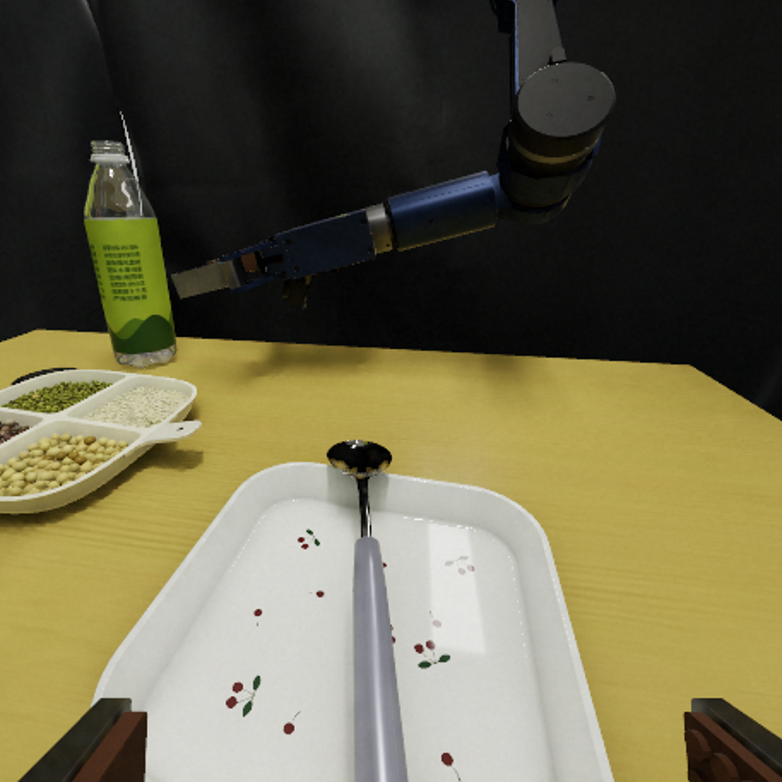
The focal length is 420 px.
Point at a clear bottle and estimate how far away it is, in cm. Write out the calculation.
Position in the image: (120, 278)
Edges: (102, 140), (152, 362)
Size in the image = sqrt((152 - 102)^2 + (362 - 140)^2) = 228 px
Real size: about 20.5 cm
Depth = focal length * real size / size in the image = 420 * 20.5 / 228 = 37.8 cm
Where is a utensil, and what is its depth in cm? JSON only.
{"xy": [377, 697], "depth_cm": 11.3}
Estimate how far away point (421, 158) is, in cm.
82.4
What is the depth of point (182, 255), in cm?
92.3
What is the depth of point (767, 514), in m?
0.236
